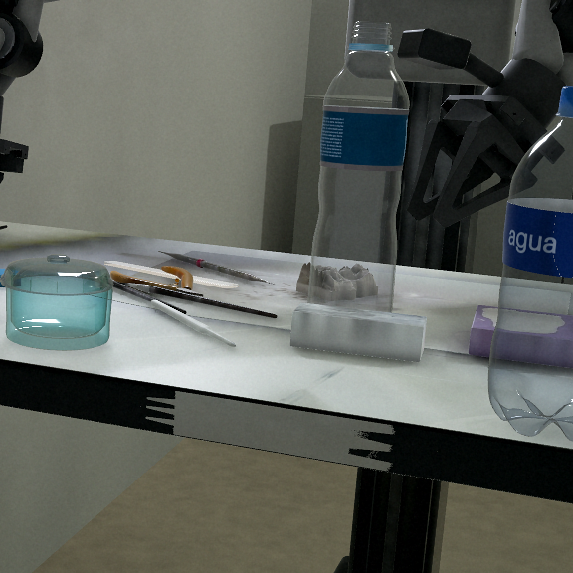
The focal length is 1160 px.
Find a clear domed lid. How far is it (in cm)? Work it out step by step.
Pixel: (62, 283)
Endpoints: (2, 275), (110, 275)
Size in the image = 110 − 2 = 108 px
Real size ≈ 7.3 cm
Distance from the camera = focal length × real size ÷ size in the image = 1160 × 7.3 ÷ 108 = 78.4 cm
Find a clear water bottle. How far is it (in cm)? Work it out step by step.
Pixel: (355, 257)
Endpoints: (349, 308), (373, 22)
Size in the image = √((373 − 349)² + (308 − 22)²) = 287 px
Real size ≈ 20.5 cm
Distance from the camera = focal length × real size ÷ size in the image = 1160 × 20.5 ÷ 287 = 82.9 cm
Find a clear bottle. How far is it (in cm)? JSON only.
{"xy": [536, 362], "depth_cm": 62.5}
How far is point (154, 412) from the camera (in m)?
0.713
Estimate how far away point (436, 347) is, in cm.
84.1
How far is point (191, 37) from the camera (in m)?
2.600
